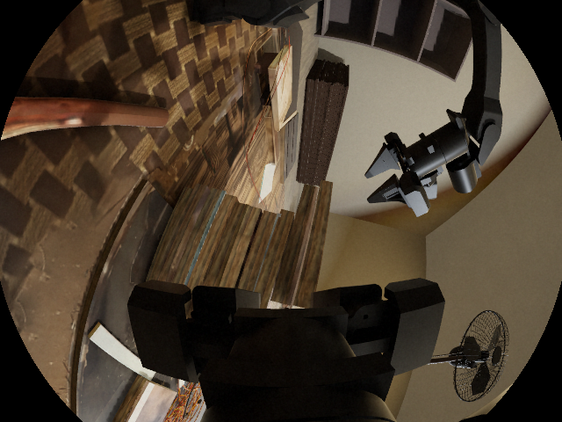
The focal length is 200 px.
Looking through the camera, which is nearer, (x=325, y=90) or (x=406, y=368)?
(x=406, y=368)

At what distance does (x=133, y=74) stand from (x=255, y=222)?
0.843 ft

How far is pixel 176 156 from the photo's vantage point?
11.21 inches

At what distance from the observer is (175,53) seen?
0.189 meters

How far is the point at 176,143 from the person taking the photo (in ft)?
0.903

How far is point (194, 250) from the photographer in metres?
0.262

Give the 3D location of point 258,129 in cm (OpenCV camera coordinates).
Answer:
(-7.6, -27.4, 63.3)

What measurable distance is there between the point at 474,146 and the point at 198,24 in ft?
1.600

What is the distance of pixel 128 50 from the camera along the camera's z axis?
122mm

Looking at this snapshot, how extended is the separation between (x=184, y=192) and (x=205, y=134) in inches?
5.03

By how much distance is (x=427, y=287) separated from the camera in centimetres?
8.6

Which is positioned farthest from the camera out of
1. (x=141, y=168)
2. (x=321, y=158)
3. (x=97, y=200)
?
(x=321, y=158)

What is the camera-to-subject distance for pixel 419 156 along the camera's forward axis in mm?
254

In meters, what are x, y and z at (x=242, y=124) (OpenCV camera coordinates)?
(-0.103, -0.234, 0.499)

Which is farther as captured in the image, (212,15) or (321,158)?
(321,158)

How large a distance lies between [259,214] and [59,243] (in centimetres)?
26.4

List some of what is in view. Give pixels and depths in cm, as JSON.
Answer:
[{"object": "tangled extension cord", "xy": [176, 411], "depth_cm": 28.7}]

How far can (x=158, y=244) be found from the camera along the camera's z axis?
0.881 ft
